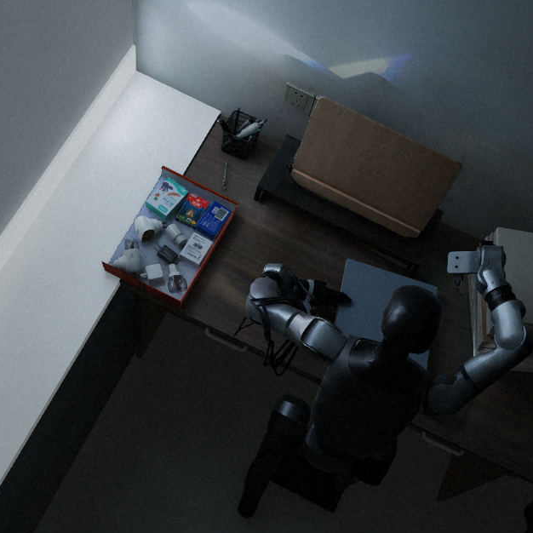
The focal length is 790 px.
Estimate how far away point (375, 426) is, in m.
1.668
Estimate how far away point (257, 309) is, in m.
1.699
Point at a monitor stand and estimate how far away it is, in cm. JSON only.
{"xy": [380, 240], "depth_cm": 203.8}
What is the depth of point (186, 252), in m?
1.980
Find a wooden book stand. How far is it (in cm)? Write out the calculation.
Position in the image: (329, 157)
Edges: (304, 137), (439, 204)
Size in pixels = √((439 − 304)² + (204 − 137)²) = 151 px
Real size ≈ 37.3 cm
Depth = focal length × real size / size in pixels = 790 × 37.3 / 151 = 195.1 cm
